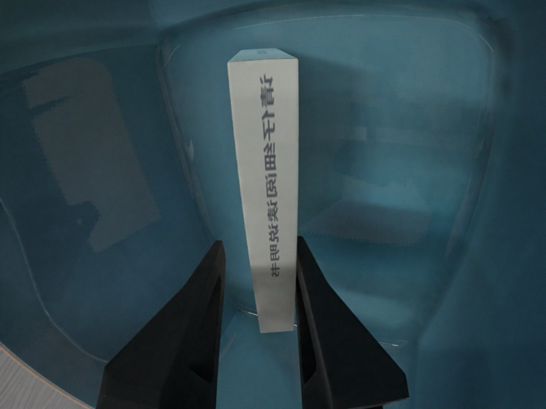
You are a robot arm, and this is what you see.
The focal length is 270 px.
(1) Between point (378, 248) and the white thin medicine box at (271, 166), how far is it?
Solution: about 11 centimetres
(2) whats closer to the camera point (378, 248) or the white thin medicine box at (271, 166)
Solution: the white thin medicine box at (271, 166)
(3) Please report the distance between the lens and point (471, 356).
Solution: about 9 centimetres
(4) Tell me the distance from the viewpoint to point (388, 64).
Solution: about 10 centimetres
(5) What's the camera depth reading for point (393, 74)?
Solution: about 10 centimetres
